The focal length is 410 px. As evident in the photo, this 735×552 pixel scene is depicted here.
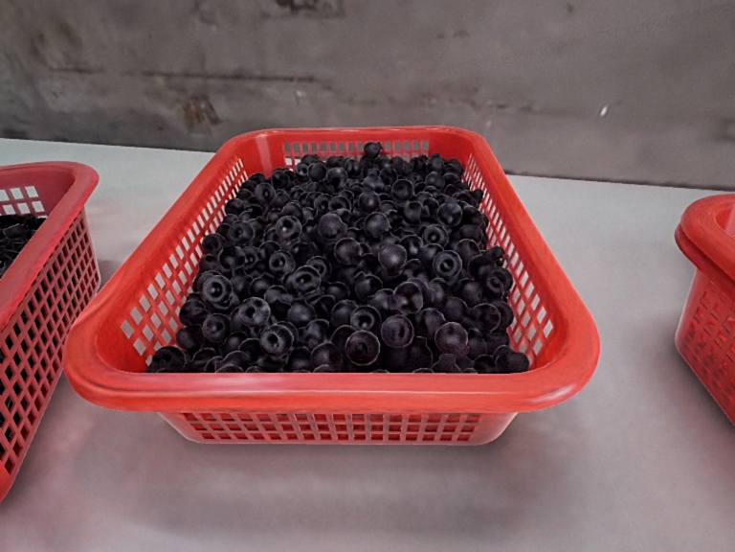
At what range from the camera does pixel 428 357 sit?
0.221m

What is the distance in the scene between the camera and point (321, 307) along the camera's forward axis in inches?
9.85

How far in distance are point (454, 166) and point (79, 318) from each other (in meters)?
0.318

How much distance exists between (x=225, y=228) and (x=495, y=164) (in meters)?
0.226

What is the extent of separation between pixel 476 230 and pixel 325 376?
0.543ft

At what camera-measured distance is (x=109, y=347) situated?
0.206 m

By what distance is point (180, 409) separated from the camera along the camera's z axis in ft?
0.548

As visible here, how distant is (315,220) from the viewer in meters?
0.305

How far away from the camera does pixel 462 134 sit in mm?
408

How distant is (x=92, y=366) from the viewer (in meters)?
0.179

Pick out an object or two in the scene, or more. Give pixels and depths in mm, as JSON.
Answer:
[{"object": "red basket", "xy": [702, 263], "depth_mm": 231}]

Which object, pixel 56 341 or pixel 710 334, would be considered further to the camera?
pixel 56 341

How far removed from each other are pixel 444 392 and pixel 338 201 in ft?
0.625

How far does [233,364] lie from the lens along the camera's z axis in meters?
0.219

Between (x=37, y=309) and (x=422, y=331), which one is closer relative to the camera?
(x=422, y=331)

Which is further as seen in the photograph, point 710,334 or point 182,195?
point 182,195

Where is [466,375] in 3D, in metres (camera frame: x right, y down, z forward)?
(0.041, 0.041, 0.169)

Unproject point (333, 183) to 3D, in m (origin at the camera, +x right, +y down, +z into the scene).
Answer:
(-0.028, -0.075, 0.333)
